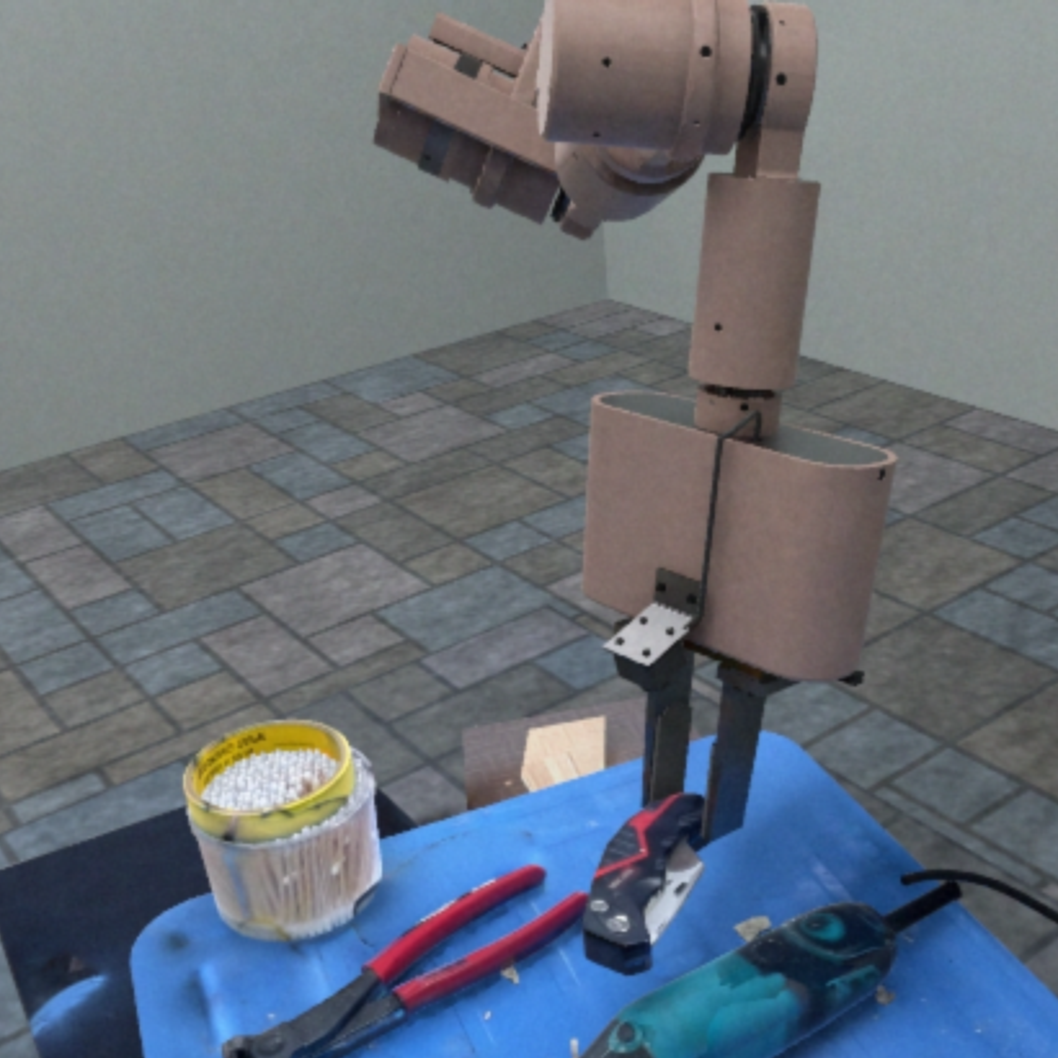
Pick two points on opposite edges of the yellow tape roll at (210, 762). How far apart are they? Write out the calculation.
Physical span ≈ 8.6 cm
Opposite edges: (185, 798), (352, 764)
Span in pixels = √((352 − 185)² + (798 − 764)²) = 170 px
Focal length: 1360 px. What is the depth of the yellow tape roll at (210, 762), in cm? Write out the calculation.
Distance from the camera = focal length × physical span / span in pixels = 1360 × 8.6 / 170 = 68.8 cm
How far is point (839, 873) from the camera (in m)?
0.748
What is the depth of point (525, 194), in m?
0.784
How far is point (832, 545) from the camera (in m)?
0.550
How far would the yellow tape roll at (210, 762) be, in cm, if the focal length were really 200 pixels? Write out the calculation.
Distance from the camera = focal length × physical span / span in pixels = 200 × 8.6 / 170 = 10.1 cm
